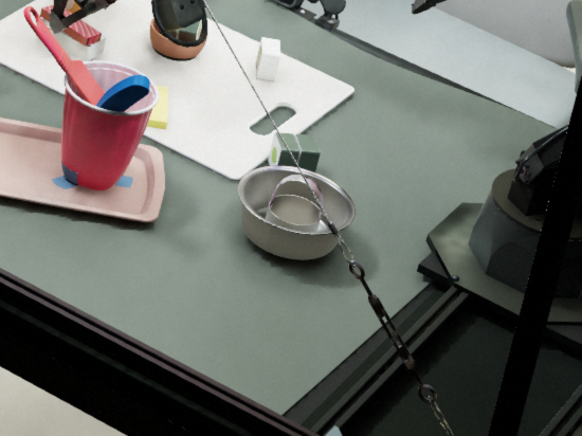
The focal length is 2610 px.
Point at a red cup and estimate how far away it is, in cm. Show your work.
Position in the image: (109, 146)
Edges: (62, 127), (141, 137)
Span in pixels = sqrt((141 - 62)**2 + (137 - 127)**2) = 80 px
True span ~ 8.2 cm
Depth = focal length * true span / span in pixels = 2610 * 8.2 / 80 = 267.5 cm
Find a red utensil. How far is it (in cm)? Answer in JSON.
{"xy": [89, 84], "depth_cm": 269.9}
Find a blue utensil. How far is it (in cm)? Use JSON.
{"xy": [132, 90], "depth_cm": 260.9}
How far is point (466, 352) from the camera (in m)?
2.564
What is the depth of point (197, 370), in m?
2.464
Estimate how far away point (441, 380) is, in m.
2.517
